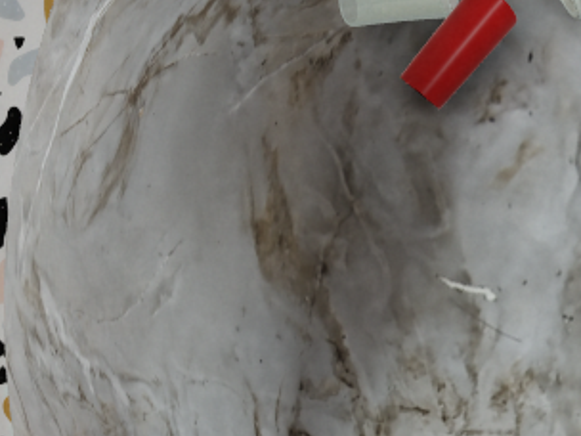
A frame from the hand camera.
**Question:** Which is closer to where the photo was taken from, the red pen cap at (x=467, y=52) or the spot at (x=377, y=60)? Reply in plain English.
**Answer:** The red pen cap at (x=467, y=52) is nearer the lens.

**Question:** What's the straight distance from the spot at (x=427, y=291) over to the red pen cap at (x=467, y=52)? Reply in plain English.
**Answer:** That's roughly 7.3 centimeters.

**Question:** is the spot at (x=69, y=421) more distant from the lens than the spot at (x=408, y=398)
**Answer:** yes

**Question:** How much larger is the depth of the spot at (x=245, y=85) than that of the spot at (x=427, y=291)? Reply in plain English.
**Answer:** It's 4.5 centimeters farther away.

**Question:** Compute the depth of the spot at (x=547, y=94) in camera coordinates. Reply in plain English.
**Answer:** The depth is 10.4 centimeters.

